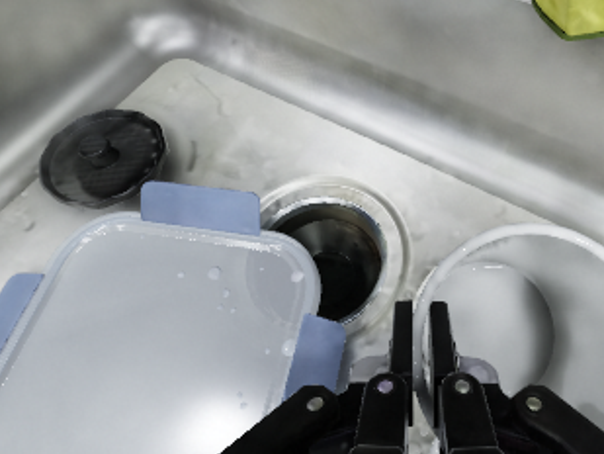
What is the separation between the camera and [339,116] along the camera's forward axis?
33.3 cm

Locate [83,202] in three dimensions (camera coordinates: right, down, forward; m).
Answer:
(-0.130, -0.020, 0.337)

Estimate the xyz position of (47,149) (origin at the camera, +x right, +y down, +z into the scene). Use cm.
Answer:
(-16.4, -5.8, 36.5)

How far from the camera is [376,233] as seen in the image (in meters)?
0.305

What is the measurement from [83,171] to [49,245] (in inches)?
2.07

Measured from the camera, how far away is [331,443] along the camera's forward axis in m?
0.125

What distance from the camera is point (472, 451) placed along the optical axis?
0.100m

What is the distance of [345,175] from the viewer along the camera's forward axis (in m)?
0.321

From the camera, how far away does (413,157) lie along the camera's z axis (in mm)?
306

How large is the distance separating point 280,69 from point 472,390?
296mm

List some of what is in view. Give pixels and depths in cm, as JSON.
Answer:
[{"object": "black disc", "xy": [104, 143], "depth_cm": 34.1}]

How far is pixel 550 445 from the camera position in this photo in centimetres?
10.5

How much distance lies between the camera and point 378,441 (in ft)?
0.368
